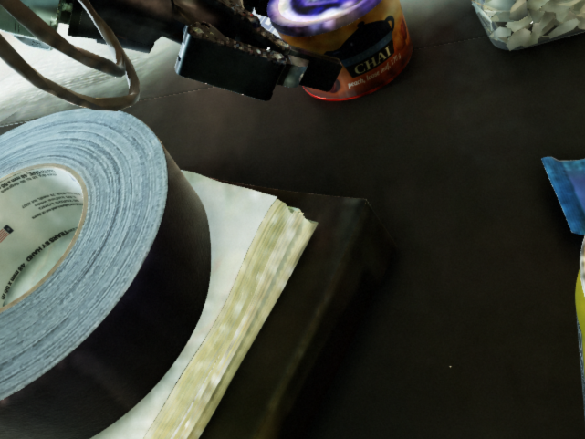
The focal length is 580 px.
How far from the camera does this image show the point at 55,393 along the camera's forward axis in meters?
0.203

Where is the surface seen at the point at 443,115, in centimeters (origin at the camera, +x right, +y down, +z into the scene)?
(9.3, -6.4, 36.1)

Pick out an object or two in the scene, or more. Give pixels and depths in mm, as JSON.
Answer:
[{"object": "blue lidded container", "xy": [303, 5], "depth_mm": 382}, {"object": "grey tape", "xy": [109, 322], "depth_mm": 203}]

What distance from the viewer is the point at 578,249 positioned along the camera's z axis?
0.275m

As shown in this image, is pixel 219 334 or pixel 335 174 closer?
pixel 219 334

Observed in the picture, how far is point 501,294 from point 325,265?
8.3cm

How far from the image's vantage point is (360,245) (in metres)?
0.283

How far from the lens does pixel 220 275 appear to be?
253 millimetres

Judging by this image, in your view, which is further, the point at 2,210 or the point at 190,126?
the point at 190,126

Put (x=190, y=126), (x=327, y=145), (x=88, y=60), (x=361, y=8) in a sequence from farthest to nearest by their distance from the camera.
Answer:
(x=190, y=126)
(x=327, y=145)
(x=361, y=8)
(x=88, y=60)

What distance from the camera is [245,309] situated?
257mm

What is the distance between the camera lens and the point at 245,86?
33.5cm

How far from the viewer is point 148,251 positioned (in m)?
0.213

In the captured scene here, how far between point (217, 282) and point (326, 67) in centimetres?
17.5

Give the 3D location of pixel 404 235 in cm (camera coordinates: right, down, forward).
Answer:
(6.0, 0.9, 31.7)

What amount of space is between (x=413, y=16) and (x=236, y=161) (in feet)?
0.570

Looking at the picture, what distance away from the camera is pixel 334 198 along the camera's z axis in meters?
0.296

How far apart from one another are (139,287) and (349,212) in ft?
0.380
